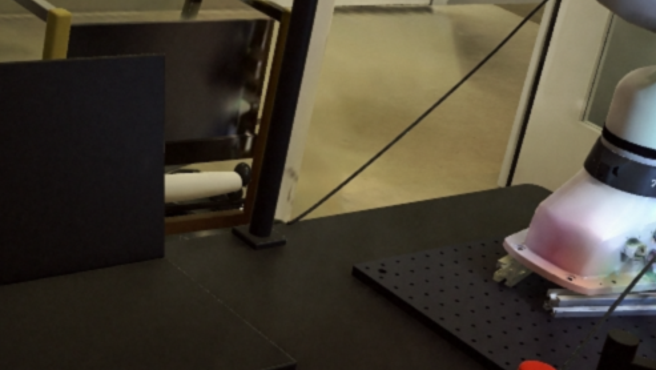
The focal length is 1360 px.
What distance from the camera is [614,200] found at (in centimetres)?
159.9

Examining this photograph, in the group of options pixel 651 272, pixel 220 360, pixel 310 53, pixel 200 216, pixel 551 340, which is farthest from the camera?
pixel 310 53

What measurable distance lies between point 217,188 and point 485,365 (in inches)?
50.79

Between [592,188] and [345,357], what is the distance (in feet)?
1.296

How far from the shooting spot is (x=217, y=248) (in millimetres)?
1603

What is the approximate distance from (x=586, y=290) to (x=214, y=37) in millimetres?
1177

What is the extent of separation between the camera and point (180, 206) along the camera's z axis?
2667 mm

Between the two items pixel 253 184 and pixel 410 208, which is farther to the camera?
pixel 253 184

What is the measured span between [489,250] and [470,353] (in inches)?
10.69

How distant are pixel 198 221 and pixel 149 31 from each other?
1.445 ft

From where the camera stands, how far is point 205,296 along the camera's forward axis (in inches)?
56.98

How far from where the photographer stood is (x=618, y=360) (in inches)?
46.20

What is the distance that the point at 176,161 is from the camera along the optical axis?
2.606 meters

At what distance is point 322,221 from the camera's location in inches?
68.40

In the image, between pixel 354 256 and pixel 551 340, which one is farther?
pixel 354 256

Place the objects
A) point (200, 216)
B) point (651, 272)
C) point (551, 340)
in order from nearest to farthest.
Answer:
point (551, 340) → point (651, 272) → point (200, 216)

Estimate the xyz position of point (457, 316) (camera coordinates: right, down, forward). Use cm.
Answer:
(14.6, 14.8, 153.6)

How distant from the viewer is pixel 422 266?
5.381ft

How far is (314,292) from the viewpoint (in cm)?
154.8

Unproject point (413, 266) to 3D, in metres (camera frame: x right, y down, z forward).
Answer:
(0.102, 0.099, 1.635)

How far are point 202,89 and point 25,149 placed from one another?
121.8 centimetres

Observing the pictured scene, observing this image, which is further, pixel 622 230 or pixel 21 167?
pixel 622 230

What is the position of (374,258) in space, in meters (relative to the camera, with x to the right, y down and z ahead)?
(0.057, 0.091, 1.664)
